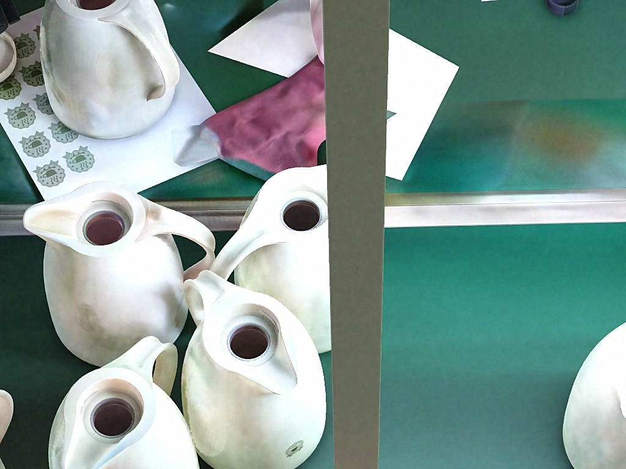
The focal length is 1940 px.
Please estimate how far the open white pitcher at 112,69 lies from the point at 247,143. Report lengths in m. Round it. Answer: 0.2 m
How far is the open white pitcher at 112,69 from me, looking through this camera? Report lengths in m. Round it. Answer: Looks like 2.1 m.
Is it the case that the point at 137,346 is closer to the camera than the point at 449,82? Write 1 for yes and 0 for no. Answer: 1
